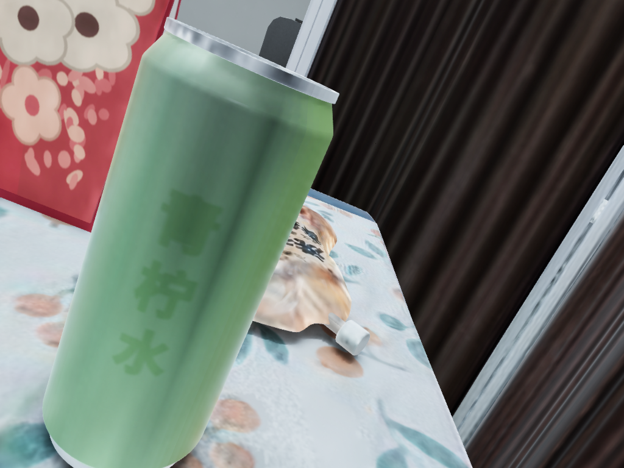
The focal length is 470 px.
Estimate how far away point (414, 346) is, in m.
0.321
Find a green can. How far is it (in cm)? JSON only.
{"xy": [189, 168], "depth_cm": 11.0}
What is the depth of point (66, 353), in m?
0.136
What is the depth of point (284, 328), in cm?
25.4
